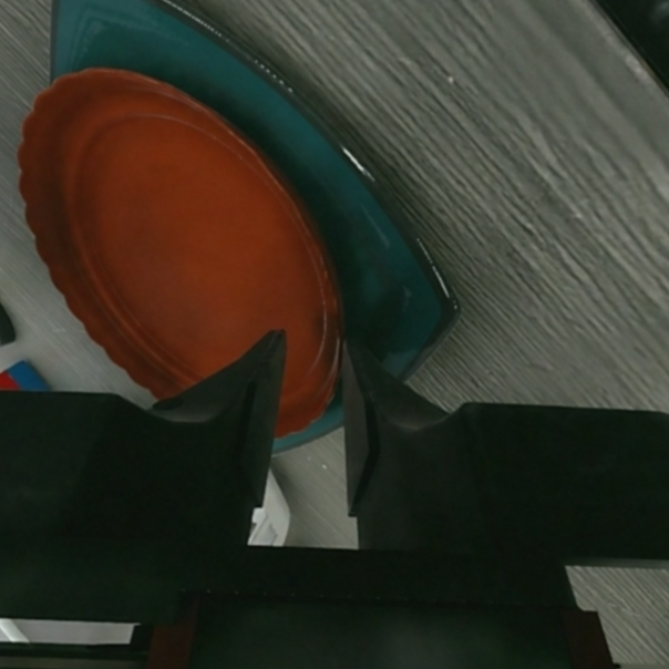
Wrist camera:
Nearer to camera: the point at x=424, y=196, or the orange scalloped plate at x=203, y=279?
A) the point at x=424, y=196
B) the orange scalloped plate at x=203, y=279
A) the point at x=424, y=196
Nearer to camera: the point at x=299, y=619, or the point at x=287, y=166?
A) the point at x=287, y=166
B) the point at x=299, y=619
B) the point at x=299, y=619
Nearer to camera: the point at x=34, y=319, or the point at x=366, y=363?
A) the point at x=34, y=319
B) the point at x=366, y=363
B) the point at x=366, y=363
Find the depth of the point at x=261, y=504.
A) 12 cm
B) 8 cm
A) 12 cm
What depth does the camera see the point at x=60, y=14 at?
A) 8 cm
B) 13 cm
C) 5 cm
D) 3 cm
B) 13 cm
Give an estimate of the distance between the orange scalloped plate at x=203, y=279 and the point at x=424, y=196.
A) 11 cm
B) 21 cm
A) 11 cm
